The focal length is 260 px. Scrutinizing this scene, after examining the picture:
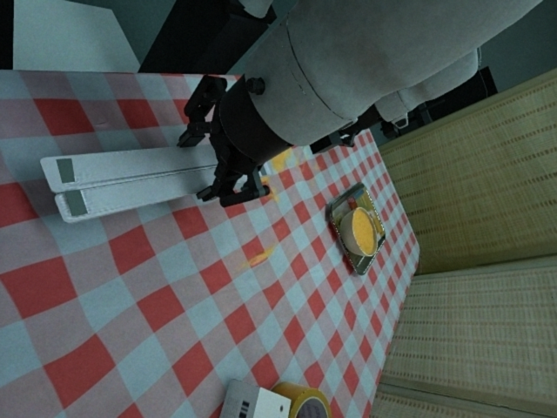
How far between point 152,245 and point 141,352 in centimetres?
12.1

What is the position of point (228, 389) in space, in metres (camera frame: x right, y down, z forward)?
(-0.067, 0.241, 0.346)

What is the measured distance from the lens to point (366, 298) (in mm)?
658

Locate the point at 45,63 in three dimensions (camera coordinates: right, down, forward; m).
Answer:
(-0.707, -0.442, 0.786)

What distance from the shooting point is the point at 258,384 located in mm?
381

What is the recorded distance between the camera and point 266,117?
0.192 metres

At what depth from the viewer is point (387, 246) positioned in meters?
0.832

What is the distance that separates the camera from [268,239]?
1.547 ft

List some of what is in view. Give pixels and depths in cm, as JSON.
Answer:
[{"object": "long white slab", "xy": [177, 170], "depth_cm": 31.3}]

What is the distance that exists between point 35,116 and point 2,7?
0.688ft

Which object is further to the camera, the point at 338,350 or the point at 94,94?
the point at 338,350

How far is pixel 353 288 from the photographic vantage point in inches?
24.70

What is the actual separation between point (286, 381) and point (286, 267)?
0.181 m

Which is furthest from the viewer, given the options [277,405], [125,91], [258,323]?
[258,323]

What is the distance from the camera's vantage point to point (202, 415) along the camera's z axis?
0.317m

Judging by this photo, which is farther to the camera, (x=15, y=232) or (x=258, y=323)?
(x=258, y=323)

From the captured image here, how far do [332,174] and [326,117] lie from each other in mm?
533

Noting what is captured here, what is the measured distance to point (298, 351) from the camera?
1.486 ft
